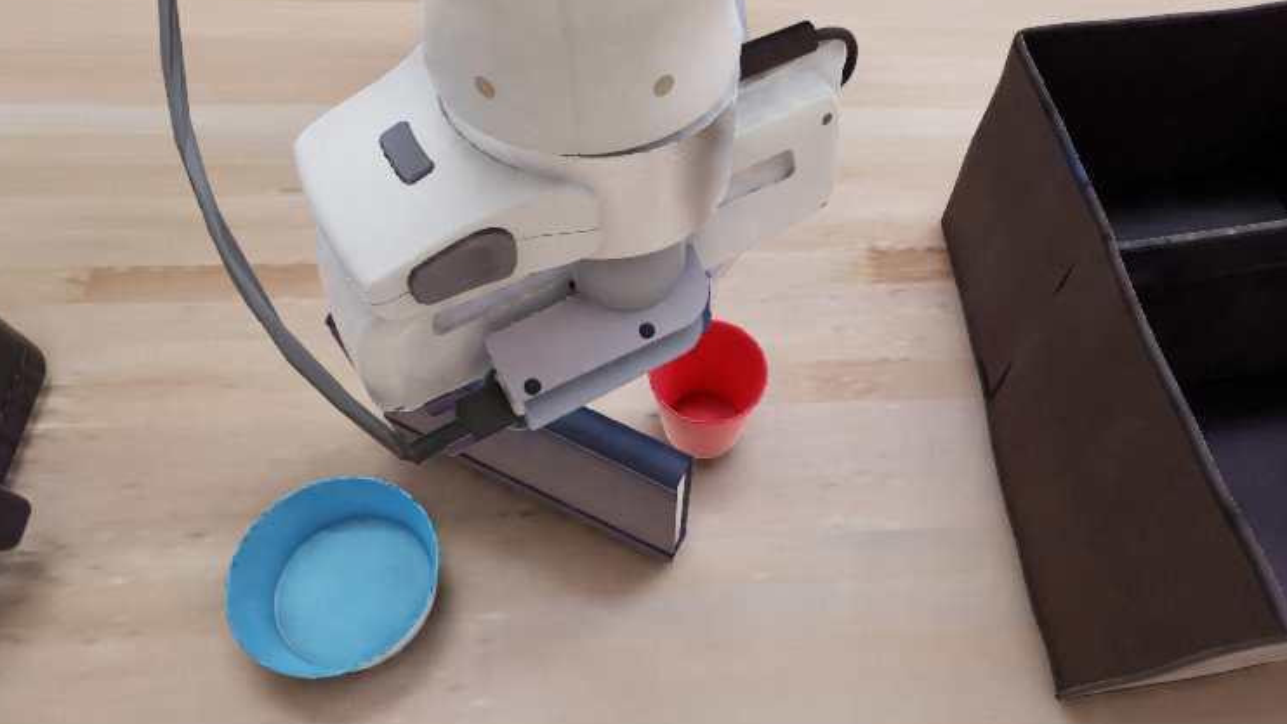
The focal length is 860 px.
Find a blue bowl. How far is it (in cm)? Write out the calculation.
Position in the image: (297, 601)
Edge pixels: (308, 484), (354, 670)
Apparent size = sqrt((354 - 308)**2 + (670 - 484)**2) = 192 px
Physical size ~ 11.5 cm
Depth = focal length * physical size / apparent size = 860 * 11.5 / 192 = 51.5 cm
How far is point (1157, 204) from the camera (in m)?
0.74
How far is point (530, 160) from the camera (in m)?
0.23
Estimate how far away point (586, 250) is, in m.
0.25
